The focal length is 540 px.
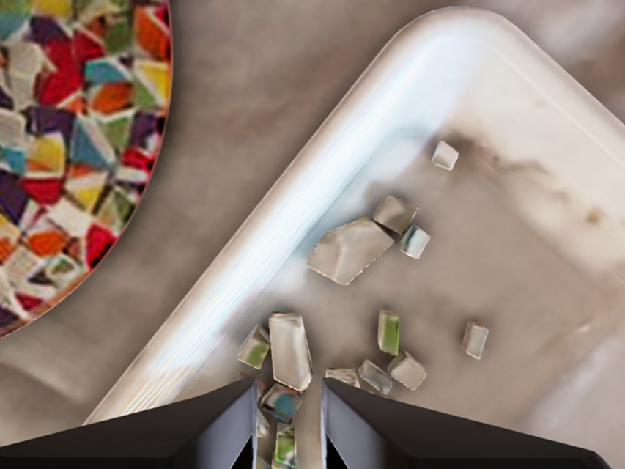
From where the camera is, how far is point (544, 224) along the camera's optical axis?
18.3cm

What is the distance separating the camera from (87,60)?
0.157 meters

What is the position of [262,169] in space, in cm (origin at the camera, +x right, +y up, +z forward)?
(-1.7, 2.2, 18.1)

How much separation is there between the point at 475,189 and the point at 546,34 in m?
0.053

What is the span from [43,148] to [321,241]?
92 millimetres

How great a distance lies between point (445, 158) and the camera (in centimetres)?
17.2

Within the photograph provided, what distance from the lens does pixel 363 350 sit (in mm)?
191

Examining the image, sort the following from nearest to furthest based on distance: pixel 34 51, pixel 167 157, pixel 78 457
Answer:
1. pixel 78 457
2. pixel 34 51
3. pixel 167 157

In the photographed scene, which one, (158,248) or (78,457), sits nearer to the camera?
(78,457)

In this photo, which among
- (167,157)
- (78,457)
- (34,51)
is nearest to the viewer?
(78,457)

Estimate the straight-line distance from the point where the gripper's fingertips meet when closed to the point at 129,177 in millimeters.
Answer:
87

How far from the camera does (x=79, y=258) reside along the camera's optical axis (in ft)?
0.548

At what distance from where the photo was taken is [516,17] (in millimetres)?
173

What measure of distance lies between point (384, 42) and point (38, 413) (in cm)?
18.0

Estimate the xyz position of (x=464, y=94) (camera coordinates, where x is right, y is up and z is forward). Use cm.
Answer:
(4.5, 4.2, 16.3)

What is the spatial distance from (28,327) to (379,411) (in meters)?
0.160

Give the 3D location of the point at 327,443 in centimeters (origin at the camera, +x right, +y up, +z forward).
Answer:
(0.3, -4.2, 10.8)

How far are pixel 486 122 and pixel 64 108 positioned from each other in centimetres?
12.8

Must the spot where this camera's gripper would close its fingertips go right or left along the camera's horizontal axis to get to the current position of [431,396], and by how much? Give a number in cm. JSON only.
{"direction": "right", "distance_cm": 4.8}

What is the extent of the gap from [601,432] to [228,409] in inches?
6.25

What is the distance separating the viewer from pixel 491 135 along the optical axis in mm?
169

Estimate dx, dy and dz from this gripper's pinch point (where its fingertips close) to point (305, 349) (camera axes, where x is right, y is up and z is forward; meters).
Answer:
(0.003, 0.001, 0.056)

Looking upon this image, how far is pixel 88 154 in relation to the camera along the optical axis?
0.530 ft

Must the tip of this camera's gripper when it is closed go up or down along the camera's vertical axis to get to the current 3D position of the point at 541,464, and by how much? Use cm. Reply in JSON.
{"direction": "up", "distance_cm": 1.9}

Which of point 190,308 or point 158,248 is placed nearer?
point 190,308

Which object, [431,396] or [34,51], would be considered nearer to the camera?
[34,51]

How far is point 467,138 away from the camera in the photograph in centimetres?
17.3
